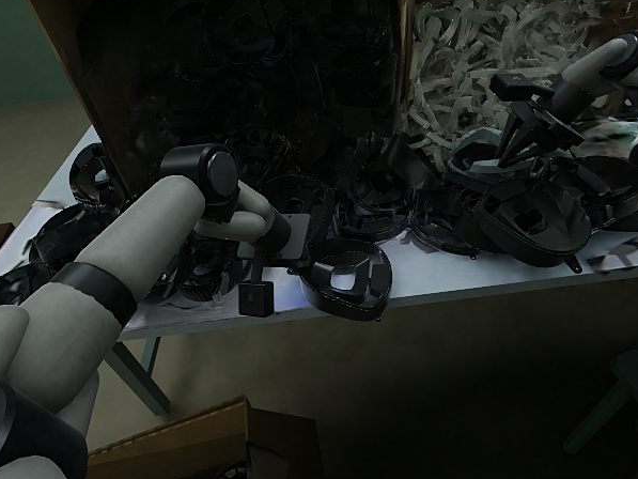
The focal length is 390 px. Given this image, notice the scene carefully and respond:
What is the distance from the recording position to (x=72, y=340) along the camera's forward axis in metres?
0.259

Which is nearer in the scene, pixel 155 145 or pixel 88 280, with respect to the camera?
pixel 88 280

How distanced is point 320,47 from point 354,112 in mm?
133

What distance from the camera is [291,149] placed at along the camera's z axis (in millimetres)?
712

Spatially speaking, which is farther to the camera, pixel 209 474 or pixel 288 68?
pixel 209 474

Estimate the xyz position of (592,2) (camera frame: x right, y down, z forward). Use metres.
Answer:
(0.534, -0.466, 0.738)

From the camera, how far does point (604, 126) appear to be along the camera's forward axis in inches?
32.40

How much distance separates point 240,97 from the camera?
2.092 ft

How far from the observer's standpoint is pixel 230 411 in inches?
33.32

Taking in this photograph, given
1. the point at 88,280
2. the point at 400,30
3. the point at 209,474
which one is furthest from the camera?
the point at 209,474

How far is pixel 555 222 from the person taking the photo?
570 mm

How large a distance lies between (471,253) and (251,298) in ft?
1.177

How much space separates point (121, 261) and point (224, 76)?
16.70 inches

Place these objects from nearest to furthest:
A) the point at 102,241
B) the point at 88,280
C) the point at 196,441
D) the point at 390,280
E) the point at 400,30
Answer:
the point at 88,280 → the point at 102,241 → the point at 390,280 → the point at 400,30 → the point at 196,441

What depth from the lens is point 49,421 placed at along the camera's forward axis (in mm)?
223

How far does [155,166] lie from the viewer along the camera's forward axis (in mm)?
736

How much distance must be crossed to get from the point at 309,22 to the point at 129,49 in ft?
1.009

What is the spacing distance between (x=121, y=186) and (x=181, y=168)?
18.64 inches

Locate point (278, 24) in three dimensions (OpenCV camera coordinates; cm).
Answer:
(-6.5, -34.3, 59.0)

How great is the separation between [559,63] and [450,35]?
209mm

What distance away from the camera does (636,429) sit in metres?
1.132

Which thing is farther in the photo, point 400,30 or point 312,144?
point 312,144

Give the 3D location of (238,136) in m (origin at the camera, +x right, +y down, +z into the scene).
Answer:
(-0.142, -0.184, 0.670)
